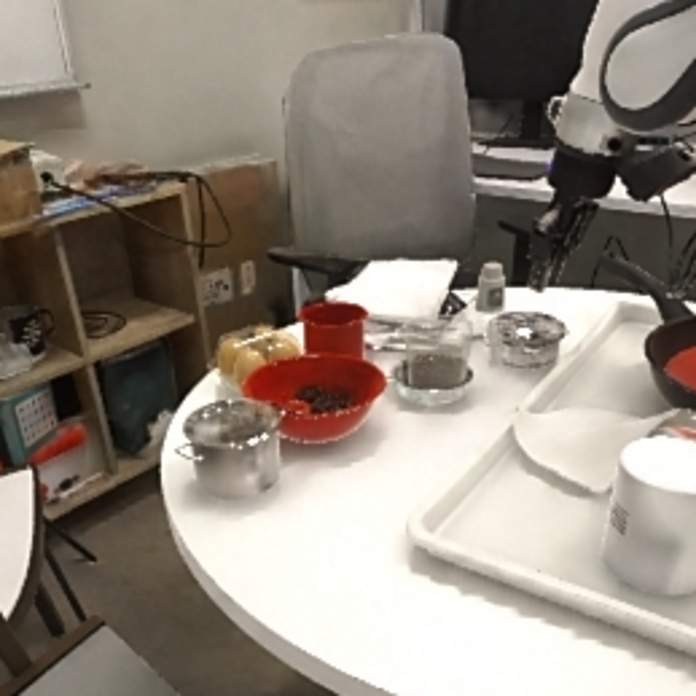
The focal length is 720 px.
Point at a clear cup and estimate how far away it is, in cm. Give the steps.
Location: (439, 353)
Endpoints: (406, 359), (502, 333)
Apparent span = sqrt((502 - 406)^2 + (359 - 333)^2) = 99 px
Actual span ≈ 12.0 cm
Depth = focal length * actual span / apparent span = 720 * 12.0 / 99 = 87.3 cm
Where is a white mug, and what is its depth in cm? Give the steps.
Location: (675, 541)
Endpoints: (646, 590), (684, 440)
Apparent span = sqrt((684 - 646)^2 + (590 - 440)^2) = 155 px
Actual span ≈ 12.3 cm
Depth = focal length * actual span / apparent span = 720 * 12.3 / 155 = 57.1 cm
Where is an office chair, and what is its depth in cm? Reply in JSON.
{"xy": [356, 151], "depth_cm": 183.1}
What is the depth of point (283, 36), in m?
2.27
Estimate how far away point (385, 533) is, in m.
0.66
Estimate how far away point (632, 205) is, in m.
1.67
